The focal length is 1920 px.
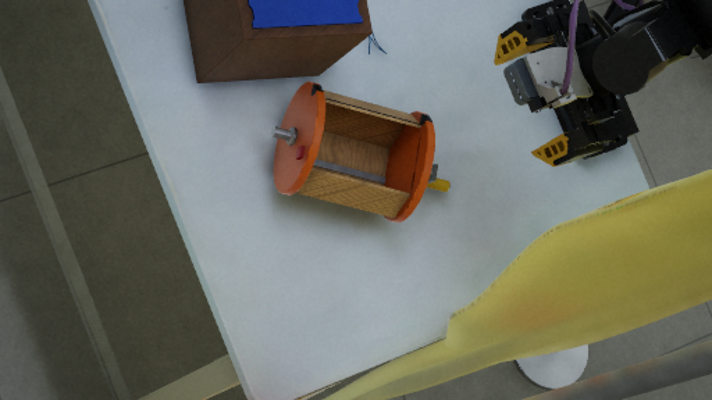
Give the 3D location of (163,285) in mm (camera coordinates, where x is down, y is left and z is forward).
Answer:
(130, 292, 2909)

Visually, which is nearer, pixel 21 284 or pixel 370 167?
pixel 370 167

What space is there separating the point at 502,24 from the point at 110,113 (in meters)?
0.799

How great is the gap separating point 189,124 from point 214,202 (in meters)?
0.094

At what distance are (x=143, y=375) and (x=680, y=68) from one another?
1142 millimetres

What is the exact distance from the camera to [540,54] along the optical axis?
187.0 centimetres

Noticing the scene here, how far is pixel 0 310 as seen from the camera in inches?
110.30

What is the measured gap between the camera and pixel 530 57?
1864mm

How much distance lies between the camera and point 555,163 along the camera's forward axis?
6.383 ft

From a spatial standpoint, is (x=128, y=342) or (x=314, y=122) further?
(x=128, y=342)

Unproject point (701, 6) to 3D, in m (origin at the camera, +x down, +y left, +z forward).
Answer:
(-0.184, -0.327, 1.817)

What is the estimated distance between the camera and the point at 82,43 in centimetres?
295.3

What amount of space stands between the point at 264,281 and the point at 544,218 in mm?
376

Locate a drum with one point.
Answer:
[373,145]

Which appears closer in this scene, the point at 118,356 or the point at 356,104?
the point at 356,104

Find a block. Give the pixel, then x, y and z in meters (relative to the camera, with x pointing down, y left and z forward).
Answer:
(228,56), at (-0.158, 0.139, 2.105)

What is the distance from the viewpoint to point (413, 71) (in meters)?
2.312

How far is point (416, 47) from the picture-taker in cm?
232.1

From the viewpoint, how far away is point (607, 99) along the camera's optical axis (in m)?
1.938
